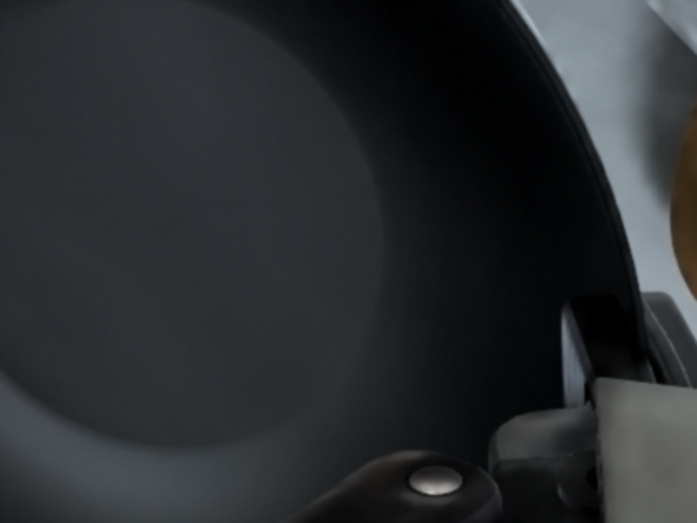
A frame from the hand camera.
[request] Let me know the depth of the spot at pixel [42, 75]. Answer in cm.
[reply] approximately 22.5 cm
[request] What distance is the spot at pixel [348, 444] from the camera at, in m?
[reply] approximately 0.234 m
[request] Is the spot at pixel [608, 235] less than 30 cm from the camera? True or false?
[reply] true
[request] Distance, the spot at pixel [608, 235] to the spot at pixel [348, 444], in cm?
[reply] approximately 8.9 cm
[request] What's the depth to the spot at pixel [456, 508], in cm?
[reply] approximately 11.6 cm
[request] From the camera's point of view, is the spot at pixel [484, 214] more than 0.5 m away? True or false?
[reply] false
